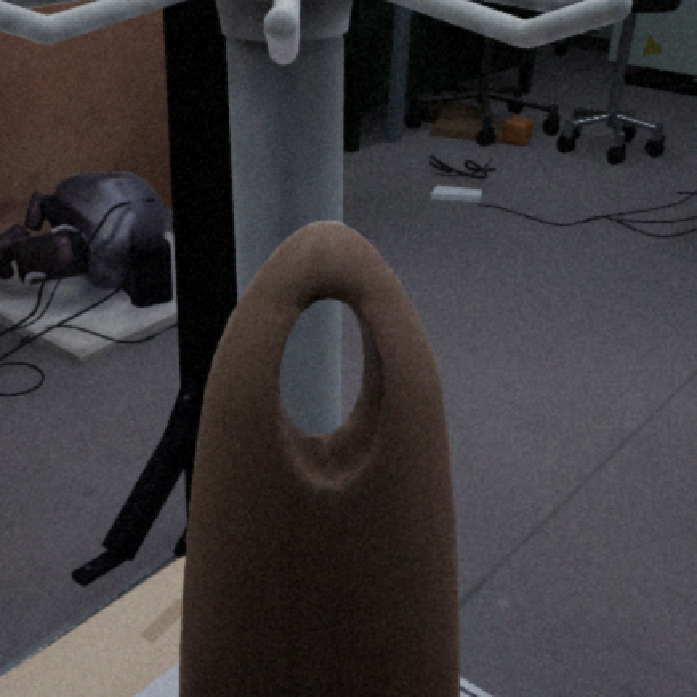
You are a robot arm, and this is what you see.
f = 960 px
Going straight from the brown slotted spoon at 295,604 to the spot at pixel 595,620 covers 1613 mm.
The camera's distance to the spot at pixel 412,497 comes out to 74 mm.
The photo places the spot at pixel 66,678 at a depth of 586 mm.
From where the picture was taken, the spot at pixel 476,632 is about 1539 mm away.
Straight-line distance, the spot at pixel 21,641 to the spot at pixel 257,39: 1489 mm.
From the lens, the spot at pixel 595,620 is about 1578 mm away.
